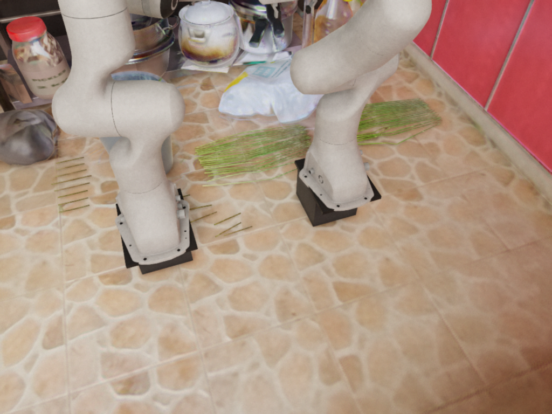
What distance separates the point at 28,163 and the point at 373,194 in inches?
43.85

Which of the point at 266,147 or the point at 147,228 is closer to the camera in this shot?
the point at 147,228

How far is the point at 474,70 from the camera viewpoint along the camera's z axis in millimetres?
1552

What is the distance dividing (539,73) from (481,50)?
24.7cm

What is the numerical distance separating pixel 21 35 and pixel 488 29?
1.488 meters

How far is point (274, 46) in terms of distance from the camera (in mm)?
1728

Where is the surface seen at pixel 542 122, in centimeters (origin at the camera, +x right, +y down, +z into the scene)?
(79.9, -25.3, 133.7)

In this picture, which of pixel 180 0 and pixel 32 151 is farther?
pixel 32 151

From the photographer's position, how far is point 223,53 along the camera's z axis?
163.2 cm

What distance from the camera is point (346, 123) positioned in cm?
107.1

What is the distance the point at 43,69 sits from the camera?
1479 millimetres

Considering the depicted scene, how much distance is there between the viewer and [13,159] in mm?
1443

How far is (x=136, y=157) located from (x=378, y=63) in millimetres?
519

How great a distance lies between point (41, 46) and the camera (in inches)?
56.89

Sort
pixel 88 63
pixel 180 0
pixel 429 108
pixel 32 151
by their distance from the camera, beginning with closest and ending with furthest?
1. pixel 88 63
2. pixel 180 0
3. pixel 32 151
4. pixel 429 108

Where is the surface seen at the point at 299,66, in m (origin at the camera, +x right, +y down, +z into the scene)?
(0.050, -0.300, 0.949)

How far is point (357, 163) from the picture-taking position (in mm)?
1151
